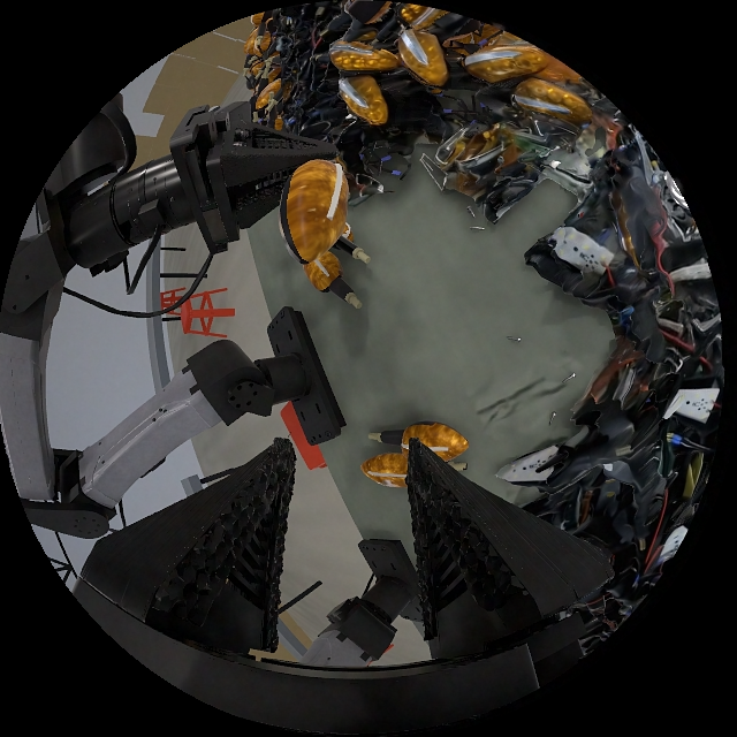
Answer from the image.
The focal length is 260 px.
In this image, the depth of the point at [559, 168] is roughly 13 centimetres.
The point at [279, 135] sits 11 centimetres from the camera.
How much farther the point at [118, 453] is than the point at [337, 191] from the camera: 5 centimetres.
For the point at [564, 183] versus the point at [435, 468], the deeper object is the point at [564, 183].
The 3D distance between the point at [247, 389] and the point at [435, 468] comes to 23 centimetres.
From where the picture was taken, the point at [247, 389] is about 24 centimetres away.
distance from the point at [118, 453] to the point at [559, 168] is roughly 50 centimetres
